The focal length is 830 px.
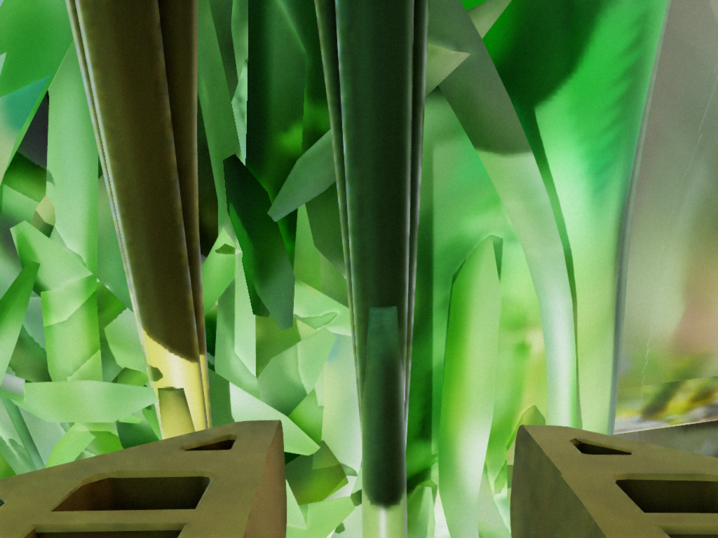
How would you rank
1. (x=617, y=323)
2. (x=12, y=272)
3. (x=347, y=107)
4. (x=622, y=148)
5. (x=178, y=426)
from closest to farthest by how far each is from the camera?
(x=347, y=107), (x=178, y=426), (x=12, y=272), (x=622, y=148), (x=617, y=323)

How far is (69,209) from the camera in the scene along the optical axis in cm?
9.9

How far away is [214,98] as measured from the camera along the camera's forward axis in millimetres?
106

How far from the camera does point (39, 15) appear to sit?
0.09m

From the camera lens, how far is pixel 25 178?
11.3cm

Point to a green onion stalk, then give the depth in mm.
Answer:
(153, 140), 81 mm

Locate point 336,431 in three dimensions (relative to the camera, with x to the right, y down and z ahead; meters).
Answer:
(-0.004, 0.028, 0.143)

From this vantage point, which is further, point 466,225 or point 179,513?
point 466,225

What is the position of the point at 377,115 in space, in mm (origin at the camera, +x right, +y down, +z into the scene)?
(2, -15, 80)

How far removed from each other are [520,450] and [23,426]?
3.13 inches

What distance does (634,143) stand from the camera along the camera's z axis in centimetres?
14.9

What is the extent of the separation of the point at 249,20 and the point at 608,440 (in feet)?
0.20

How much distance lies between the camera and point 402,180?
8.4 cm

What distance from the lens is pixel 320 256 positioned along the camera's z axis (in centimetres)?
12.2

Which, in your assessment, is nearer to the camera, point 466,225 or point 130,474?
point 130,474

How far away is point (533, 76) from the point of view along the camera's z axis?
11.8 centimetres

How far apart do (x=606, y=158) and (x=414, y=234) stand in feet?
0.21

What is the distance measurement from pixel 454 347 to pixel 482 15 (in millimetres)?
61
